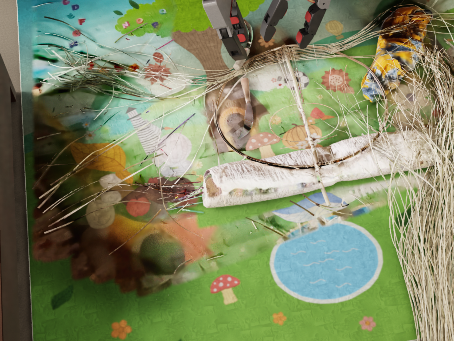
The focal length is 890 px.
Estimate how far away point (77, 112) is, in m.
2.898
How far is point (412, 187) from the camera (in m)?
2.702
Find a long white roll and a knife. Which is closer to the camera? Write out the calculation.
Long white roll: pixel (258, 183), depth ~ 263.4 cm
Knife: pixel (244, 81), depth ~ 290.6 cm
Compare the depths: 263.4 < 290.6
Closer: long white roll
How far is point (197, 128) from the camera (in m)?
2.847
